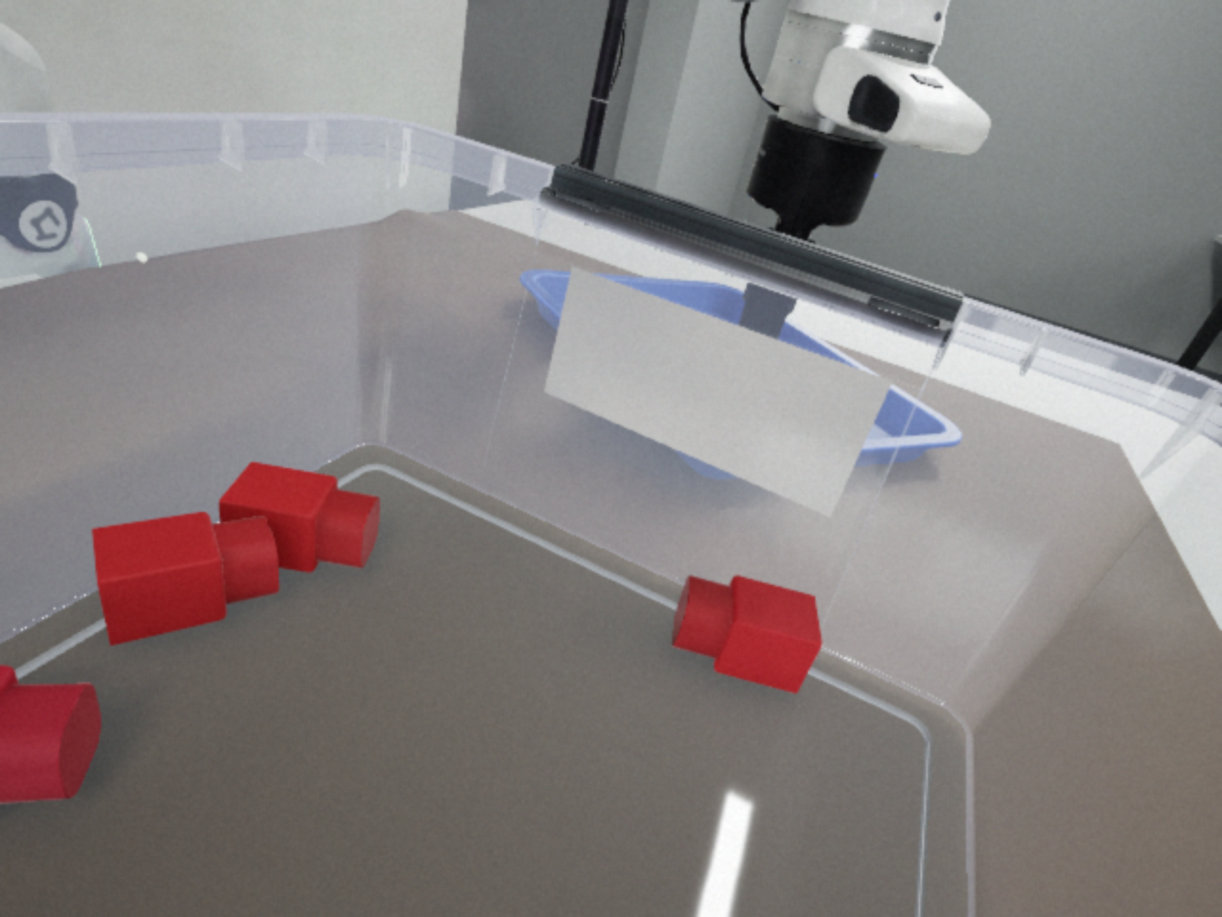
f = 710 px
Q: how wide is the red block at (x=741, y=627), more than 2.8 inches? Return a boolean.
A: False
